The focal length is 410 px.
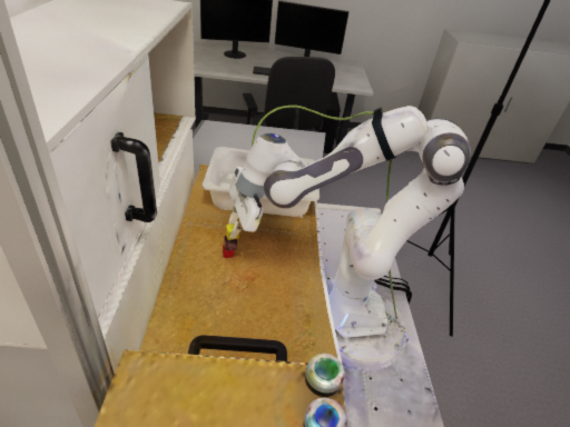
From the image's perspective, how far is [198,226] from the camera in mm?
1386

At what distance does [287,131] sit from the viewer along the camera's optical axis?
244.5 cm

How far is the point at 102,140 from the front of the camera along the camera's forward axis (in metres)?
0.721

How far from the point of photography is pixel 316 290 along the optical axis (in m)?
1.218

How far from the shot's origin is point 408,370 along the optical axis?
127.0 centimetres

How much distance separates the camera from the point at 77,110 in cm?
62.2

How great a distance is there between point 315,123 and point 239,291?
2.069 meters

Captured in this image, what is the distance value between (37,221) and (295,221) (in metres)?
1.049

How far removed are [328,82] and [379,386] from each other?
210.2cm

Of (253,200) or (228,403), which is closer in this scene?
(228,403)

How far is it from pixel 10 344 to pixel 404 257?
2543mm

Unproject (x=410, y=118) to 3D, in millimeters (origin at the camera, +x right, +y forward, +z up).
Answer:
(292, 945, 222)

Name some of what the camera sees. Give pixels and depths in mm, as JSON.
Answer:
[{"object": "blue push button lens", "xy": [331, 419], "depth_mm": 672}, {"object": "green push button lens", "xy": [327, 366], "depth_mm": 746}, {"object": "blue-topped push button", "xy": [311, 408], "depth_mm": 686}, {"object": "green-topped push button", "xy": [321, 386], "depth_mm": 723}]

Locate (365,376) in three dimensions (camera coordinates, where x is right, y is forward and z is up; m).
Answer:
(0.246, 1.239, -0.498)

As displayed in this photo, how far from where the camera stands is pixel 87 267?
711mm

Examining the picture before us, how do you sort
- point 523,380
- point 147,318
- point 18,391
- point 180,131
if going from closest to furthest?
point 18,391 < point 147,318 < point 180,131 < point 523,380

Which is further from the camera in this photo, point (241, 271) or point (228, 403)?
point (241, 271)

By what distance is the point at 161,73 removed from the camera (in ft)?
4.633
